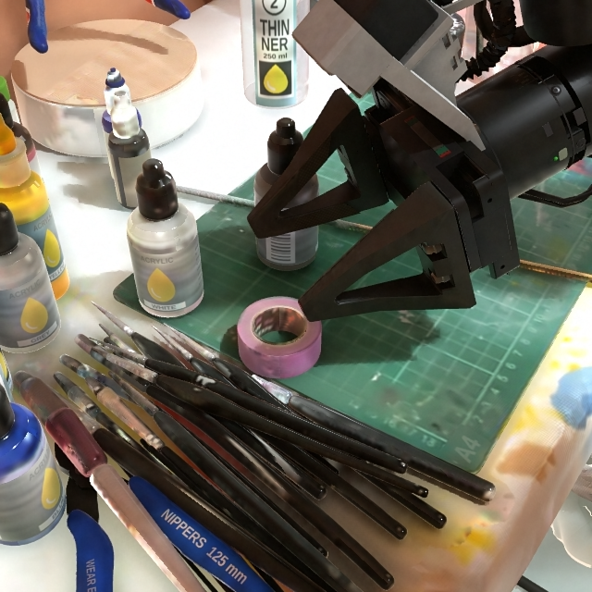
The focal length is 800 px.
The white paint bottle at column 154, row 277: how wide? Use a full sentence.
A grasp on the white paint bottle at column 154, row 277 requires a jaw opening of about 0.035 m.
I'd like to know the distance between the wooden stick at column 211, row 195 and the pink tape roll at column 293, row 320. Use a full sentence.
The wooden stick at column 211, row 195 and the pink tape roll at column 293, row 320 are 0.129 m apart.
